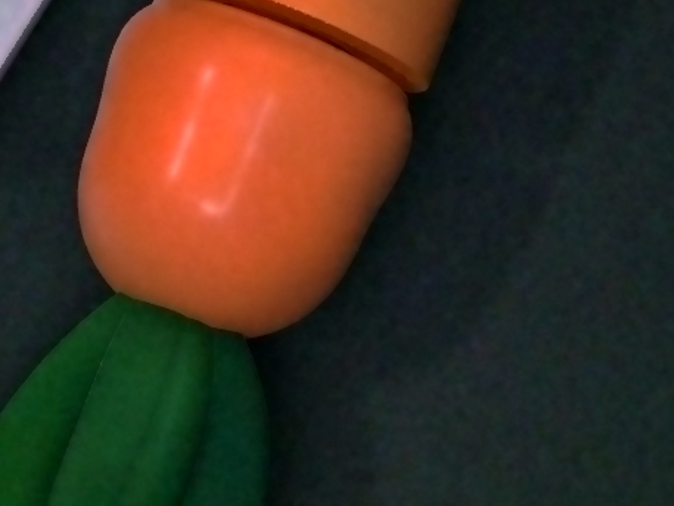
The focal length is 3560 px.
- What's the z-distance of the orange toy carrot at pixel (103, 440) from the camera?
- roughly 0.444 m
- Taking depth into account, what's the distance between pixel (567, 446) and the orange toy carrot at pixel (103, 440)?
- roughly 0.064 m
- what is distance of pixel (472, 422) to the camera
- roughly 0.469 m
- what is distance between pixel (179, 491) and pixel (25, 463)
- roughly 0.020 m
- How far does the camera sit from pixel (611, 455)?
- roughly 0.467 m
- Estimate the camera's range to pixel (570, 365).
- roughly 0.470 m
